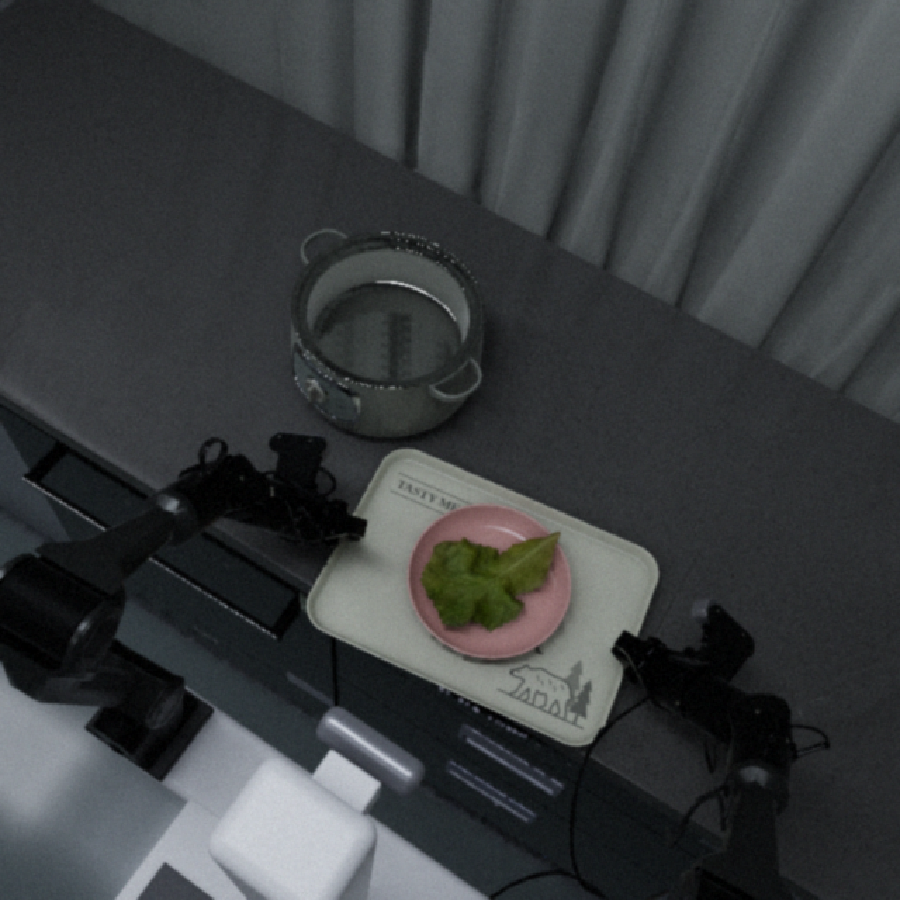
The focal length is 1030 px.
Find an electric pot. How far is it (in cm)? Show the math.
Pixel: (360, 312)
Edge pixels: (382, 437), (391, 232)
Size in pixels = √((391 − 382)² + (437 − 232)²) = 205 px
Real size ≈ 27.3 cm
Distance = focal length × real size / size in pixels = 1030 × 27.3 / 205 = 137.2 cm
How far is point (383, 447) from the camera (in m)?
1.34
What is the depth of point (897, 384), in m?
1.38
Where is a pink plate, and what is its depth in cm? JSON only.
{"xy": [461, 522], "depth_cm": 128.5}
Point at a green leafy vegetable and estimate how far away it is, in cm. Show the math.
Pixel: (483, 577)
Edge pixels: (424, 588), (545, 580)
Size in pixels = √((545 − 424)² + (588 − 580)²) = 121 px
Real size ≈ 14.7 cm
Distance = focal length × real size / size in pixels = 1030 × 14.7 / 121 = 125.1 cm
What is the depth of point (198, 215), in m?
1.51
